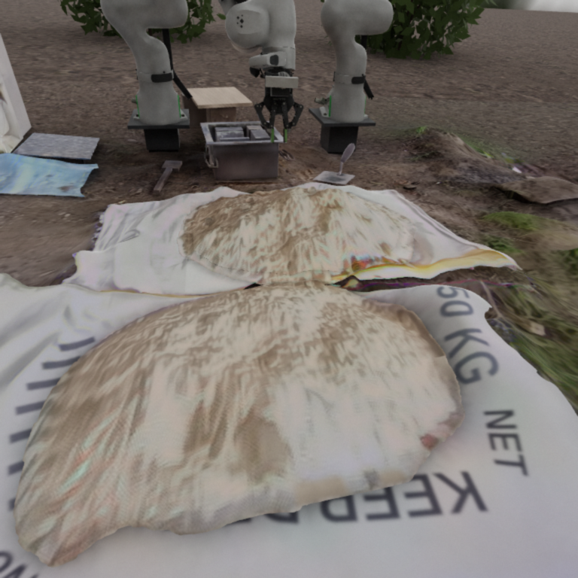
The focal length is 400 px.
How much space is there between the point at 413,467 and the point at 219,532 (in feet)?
0.708

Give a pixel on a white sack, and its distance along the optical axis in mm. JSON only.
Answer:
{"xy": [424, 266], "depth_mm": 862}

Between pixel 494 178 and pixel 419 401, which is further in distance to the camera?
pixel 494 178

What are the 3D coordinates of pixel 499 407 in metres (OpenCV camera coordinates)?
(0.265, 0.149, 0.509)

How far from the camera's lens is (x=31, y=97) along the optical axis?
2029 millimetres

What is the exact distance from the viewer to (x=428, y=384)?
55.7 centimetres

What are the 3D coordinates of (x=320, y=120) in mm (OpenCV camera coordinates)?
(122, -644, 1546)

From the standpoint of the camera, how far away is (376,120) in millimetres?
2150

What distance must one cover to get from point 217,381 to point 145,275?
356 mm

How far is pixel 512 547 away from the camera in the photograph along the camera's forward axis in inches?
14.72

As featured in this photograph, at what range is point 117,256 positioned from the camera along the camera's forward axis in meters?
0.812

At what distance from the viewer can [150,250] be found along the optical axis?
86.1 cm

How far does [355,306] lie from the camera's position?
2.393 ft

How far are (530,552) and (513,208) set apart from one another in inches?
39.33

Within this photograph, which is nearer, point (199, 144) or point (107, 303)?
point (107, 303)

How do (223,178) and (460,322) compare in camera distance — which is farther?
(223,178)

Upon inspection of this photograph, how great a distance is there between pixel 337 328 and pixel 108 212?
687 mm

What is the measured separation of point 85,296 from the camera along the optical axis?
2.217 ft
